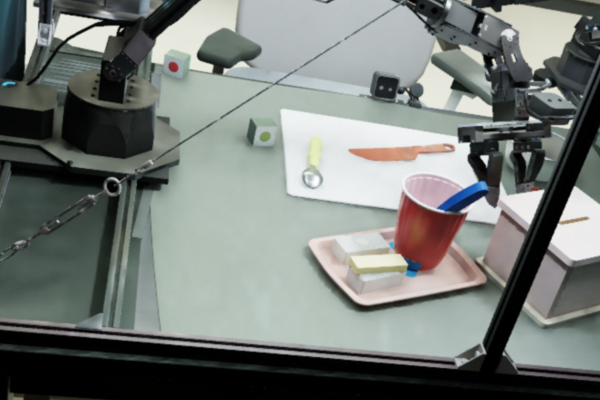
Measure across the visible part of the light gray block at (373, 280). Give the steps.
Physical size: about 7.7 cm
Edges: (345, 278), (402, 284)
Size in pixels = sqrt((402 - 345)^2 + (284 - 278)^2) = 57 px
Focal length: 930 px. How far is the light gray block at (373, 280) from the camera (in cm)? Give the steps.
Depth = focal length * physical size / size in pixels = 930 * 7.7 / 57 = 125.6 cm
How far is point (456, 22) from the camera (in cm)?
126.3
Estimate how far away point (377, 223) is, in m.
1.34
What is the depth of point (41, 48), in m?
1.55
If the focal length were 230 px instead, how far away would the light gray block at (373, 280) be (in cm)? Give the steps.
Depth = focal length * physical size / size in pixels = 230 * 7.7 / 57 = 31.1 cm
